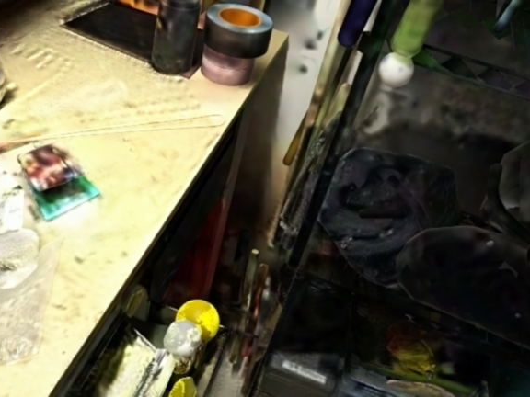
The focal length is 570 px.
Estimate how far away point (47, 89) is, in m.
1.065
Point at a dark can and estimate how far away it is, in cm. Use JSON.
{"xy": [171, 19], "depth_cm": 111.0}
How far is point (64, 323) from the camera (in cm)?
68.1
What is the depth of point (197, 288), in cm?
151.8
